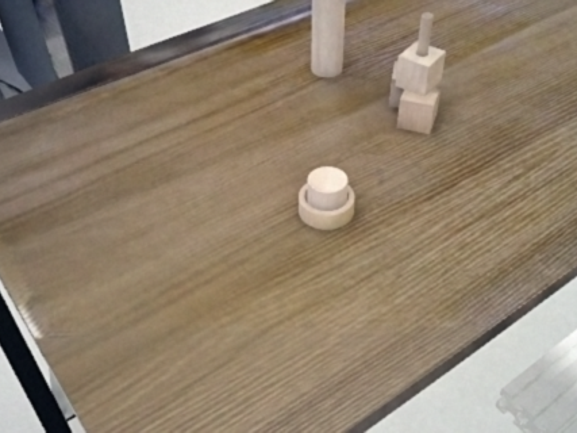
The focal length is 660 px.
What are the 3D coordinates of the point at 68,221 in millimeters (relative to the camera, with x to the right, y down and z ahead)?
(-162, 3, 490)

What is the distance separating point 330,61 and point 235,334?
0.30 metres

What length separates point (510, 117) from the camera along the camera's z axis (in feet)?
1.89

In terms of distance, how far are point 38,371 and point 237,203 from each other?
25.8cm

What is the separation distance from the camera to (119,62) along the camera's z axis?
645 millimetres

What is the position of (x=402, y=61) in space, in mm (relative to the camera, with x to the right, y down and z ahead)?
(93, -126, 541)

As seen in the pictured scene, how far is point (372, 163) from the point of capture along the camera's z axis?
1.748 feet

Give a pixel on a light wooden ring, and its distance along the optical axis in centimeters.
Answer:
(312, 215), 47.2 centimeters

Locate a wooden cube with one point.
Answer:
(411, 119)

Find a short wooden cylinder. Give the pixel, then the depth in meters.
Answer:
(324, 181), 0.470 meters

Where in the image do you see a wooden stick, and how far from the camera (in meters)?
(426, 23), 0.518 meters

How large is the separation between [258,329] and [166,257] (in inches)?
3.57

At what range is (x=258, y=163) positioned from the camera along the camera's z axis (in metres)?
0.54

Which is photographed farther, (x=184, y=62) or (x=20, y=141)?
(x=184, y=62)

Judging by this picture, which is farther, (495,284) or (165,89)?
(165,89)

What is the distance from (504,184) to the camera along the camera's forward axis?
51.1 centimetres

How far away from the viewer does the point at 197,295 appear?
437mm

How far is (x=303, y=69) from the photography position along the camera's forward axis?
2.089 feet

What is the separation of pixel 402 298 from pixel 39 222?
268 millimetres

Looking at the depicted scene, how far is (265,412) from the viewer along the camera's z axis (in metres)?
0.37

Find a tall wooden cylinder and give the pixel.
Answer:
[324,31]

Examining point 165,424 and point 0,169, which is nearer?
point 165,424
